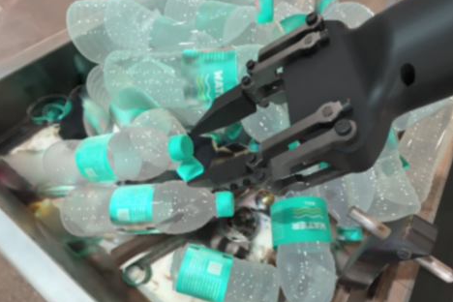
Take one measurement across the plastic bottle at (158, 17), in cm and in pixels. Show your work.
Physical size ≈ 23.4 cm
Edge pixels: (67, 30), (255, 5)
Size in the image = √((255 - 67)² + (30 - 5)²) = 190 px
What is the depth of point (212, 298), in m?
0.261
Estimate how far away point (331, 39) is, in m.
0.127
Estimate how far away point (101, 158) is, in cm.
27.5
